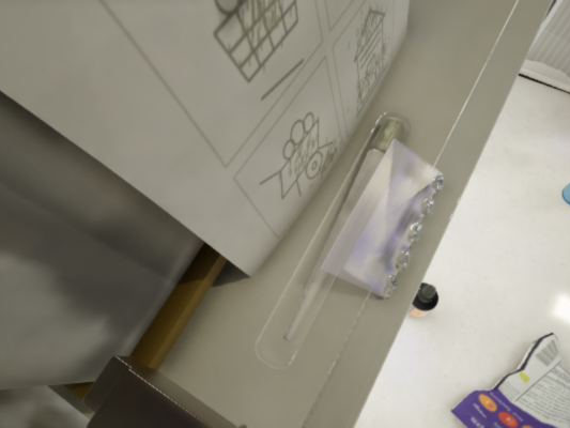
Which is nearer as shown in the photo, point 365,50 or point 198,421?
point 198,421

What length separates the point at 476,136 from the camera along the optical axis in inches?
7.73

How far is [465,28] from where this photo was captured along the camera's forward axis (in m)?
0.23

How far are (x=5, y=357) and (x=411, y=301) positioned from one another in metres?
0.14

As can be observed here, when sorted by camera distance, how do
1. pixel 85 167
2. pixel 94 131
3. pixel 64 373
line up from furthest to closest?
pixel 64 373 → pixel 85 167 → pixel 94 131

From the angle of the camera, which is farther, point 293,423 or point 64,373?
point 293,423

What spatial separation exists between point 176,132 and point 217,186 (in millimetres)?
30

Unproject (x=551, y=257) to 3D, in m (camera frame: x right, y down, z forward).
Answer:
(0.487, 0.079, 0.672)

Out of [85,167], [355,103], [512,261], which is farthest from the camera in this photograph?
[512,261]

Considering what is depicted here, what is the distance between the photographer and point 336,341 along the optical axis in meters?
0.17

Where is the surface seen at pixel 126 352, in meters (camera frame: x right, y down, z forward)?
(-0.064, 0.056, 0.159)

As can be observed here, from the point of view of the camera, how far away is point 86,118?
0.07 metres

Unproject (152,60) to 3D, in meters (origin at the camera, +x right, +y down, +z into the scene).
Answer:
(-0.026, -0.030, 0.077)

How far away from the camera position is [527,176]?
2.416 ft

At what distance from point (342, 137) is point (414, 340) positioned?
56.1cm

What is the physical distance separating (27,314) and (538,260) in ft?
2.56

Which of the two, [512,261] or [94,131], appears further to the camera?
[512,261]

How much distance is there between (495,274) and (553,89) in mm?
450

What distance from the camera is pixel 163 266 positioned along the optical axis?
154 mm

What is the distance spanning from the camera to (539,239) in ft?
2.25

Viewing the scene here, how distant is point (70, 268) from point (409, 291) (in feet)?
0.44

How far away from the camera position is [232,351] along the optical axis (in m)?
0.17

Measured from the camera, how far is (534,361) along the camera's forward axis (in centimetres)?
58.3
